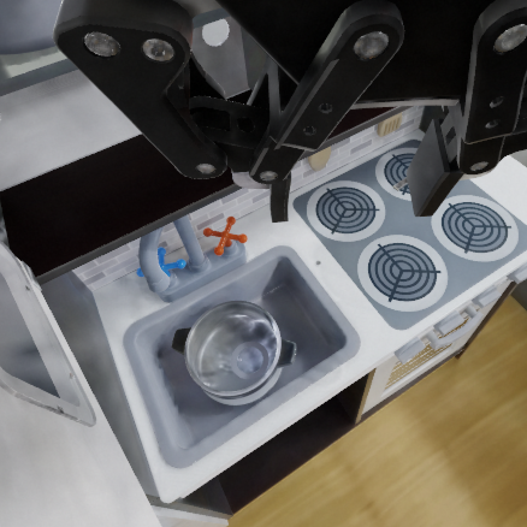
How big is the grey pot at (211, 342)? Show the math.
True span ≈ 13.0 cm
Edges: (203, 314), (269, 390)
Apparent span = √((269 - 203)² + (390 - 314)²) = 101 px
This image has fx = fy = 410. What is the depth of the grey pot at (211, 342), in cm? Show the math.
Distance from the camera = focal length · true span / apparent span = 410 · 13.0 / 101 = 52.8 cm
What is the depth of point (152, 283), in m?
0.435
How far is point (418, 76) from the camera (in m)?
0.090
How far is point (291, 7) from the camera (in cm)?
7.2
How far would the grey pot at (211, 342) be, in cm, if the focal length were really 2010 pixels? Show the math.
Distance from the camera = focal length · true span / apparent span = 2010 · 13.0 / 101 = 258.7 cm
